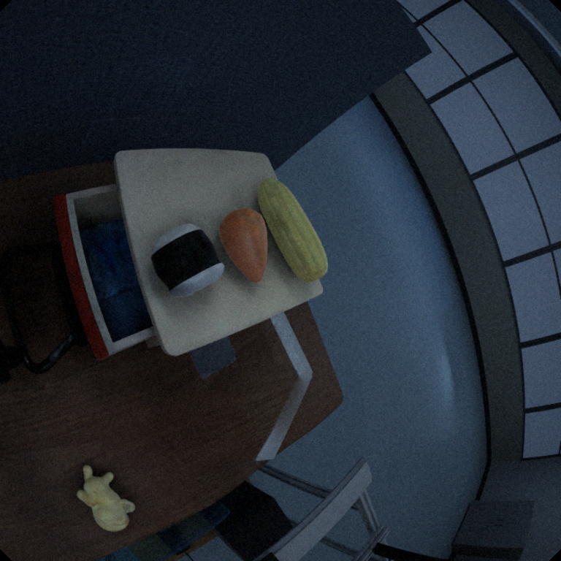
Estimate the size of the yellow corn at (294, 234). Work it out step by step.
Actual size: about 9.0 cm
Edges: (263, 180), (319, 278)
Size in pixels = sqrt((319 - 263)^2 + (278 - 180)^2) = 113 px
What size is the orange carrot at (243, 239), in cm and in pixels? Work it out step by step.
Actual size: about 4.4 cm
Edges: (243, 208), (243, 273)
Size in pixels = 273 - 208 = 65 px
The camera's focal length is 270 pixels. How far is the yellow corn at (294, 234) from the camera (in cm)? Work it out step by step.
Depth = focal length * actual size / size in pixels = 270 * 9.0 / 113 = 21.5 cm
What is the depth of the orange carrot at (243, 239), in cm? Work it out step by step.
Depth = focal length * actual size / size in pixels = 270 * 4.4 / 65 = 18.3 cm
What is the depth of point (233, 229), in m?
0.167
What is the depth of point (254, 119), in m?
0.297
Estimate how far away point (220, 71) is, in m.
0.197
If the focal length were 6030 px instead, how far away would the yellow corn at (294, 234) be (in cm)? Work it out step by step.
Depth = focal length * actual size / size in pixels = 6030 * 9.0 / 113 = 480.3 cm
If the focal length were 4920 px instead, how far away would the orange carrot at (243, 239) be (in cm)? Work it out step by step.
Depth = focal length * actual size / size in pixels = 4920 * 4.4 / 65 = 333.0 cm
